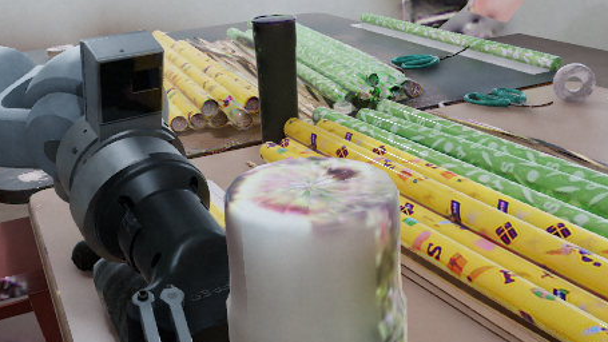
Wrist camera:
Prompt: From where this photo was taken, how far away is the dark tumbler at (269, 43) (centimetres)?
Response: 91.5 cm.

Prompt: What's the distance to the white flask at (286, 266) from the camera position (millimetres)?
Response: 213 mm.

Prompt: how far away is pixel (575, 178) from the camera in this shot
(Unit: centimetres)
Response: 70.4 cm.

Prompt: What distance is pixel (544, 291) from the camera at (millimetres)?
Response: 558 mm.

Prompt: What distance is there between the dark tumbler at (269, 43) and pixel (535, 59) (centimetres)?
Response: 64.2 cm.

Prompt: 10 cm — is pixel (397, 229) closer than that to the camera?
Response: No.

